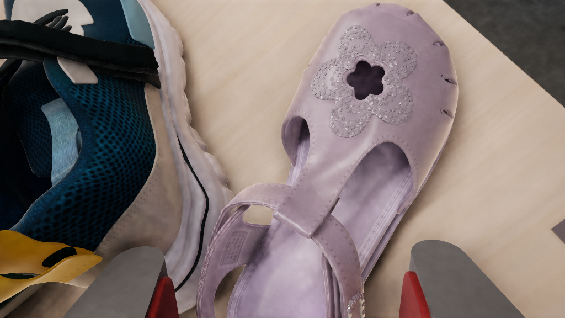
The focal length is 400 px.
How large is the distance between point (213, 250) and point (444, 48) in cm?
12.6

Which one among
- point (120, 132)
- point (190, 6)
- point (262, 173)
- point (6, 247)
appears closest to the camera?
point (6, 247)

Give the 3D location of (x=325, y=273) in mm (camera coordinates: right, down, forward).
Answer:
(15, 40, 142)

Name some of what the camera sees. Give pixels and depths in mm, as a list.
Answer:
- purple sandal [363,90]: 191 mm

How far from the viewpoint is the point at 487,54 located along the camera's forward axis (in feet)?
0.634

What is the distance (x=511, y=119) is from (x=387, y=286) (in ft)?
0.311

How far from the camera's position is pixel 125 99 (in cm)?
17.3

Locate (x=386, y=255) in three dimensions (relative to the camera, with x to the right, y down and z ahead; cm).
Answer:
(4.9, 4.5, 18.9)

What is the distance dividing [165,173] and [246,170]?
54 millimetres

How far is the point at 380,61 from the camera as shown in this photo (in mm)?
160

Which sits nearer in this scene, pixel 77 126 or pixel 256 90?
pixel 77 126

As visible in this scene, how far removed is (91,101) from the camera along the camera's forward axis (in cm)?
15.7

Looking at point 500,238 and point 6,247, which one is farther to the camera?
point 500,238

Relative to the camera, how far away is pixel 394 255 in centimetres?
18.8

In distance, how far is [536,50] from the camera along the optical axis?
0.777m

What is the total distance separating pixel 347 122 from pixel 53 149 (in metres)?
0.129

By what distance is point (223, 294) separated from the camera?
209 millimetres

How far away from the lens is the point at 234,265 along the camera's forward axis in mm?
185
